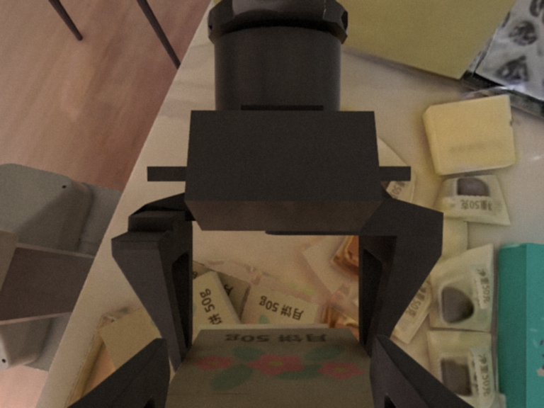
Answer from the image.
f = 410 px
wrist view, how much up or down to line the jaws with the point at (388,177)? Up by 3.0 cm
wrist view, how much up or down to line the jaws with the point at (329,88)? Up by 6.0 cm
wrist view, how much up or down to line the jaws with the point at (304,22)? Up by 8.5 cm
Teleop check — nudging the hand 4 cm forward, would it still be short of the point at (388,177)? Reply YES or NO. YES
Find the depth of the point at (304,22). 16.0 cm
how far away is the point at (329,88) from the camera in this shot 16.7 cm
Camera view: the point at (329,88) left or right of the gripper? Right
